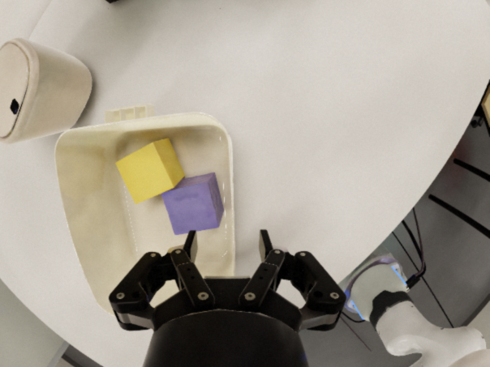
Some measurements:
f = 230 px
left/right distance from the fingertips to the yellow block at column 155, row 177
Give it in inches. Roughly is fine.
3 in left

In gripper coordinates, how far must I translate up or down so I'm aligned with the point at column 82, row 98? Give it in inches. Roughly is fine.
6 in up

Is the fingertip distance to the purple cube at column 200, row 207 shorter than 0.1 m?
yes

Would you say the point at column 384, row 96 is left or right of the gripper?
right

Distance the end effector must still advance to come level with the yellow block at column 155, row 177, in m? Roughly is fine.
0.06 m

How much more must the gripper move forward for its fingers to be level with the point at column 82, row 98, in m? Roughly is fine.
0.11 m

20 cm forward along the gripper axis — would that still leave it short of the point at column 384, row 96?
no

